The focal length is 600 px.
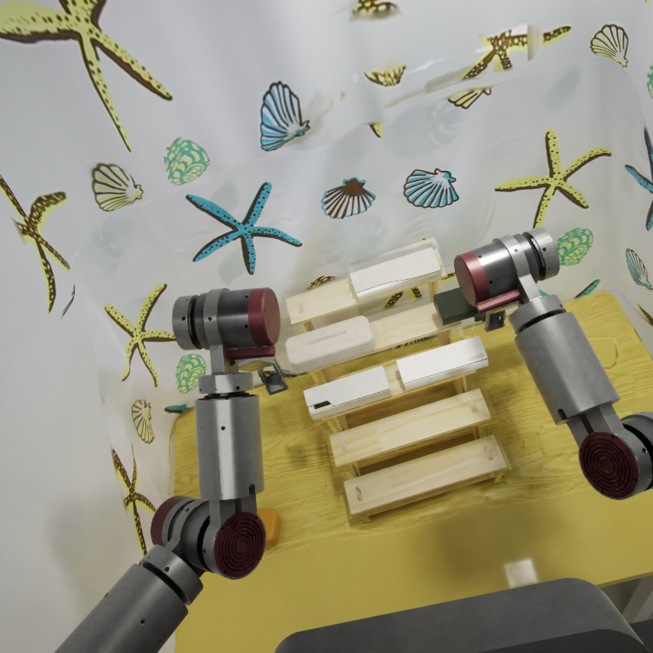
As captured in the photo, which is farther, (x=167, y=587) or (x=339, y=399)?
(x=339, y=399)

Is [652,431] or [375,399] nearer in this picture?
[652,431]

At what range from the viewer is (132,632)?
0.598 m

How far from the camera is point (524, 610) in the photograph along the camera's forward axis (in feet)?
0.800

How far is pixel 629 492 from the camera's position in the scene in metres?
0.608

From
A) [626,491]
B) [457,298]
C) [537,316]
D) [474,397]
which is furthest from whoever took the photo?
[474,397]

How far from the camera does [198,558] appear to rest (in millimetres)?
658

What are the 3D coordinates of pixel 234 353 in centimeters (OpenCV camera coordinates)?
(-10.3, 3.0, 67.0)

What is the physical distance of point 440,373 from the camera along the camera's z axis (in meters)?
1.089

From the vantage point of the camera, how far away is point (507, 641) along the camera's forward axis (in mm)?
226

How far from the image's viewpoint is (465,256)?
0.703 meters

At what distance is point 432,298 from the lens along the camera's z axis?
1.189m

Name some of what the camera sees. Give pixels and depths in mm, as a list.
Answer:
- light wood step shelf (460,468): 1116 mm
- white rectangular box (383,274): 1098 mm

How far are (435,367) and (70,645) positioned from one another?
2.354 feet

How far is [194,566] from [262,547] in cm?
8.2

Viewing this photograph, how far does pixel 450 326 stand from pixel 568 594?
871 mm

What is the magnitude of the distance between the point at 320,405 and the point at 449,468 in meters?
0.267

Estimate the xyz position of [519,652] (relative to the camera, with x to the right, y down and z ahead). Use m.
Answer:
(0.072, 0.121, 0.222)
